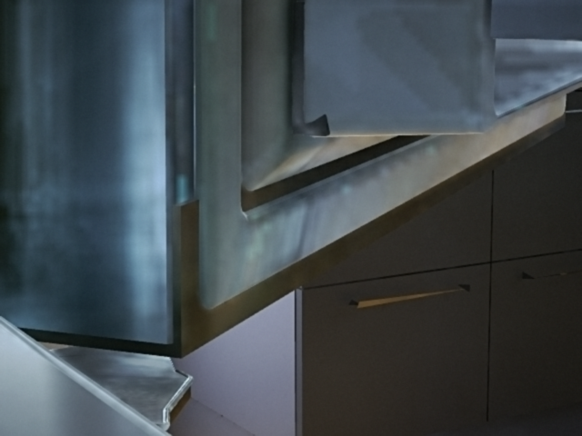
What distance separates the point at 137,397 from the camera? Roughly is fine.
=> Approximately 26 cm
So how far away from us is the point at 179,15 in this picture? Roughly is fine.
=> Approximately 25 cm
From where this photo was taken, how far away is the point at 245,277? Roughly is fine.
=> Approximately 29 cm
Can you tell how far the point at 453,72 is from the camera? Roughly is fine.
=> Approximately 27 cm
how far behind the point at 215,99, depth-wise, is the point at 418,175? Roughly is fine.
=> Approximately 15 cm
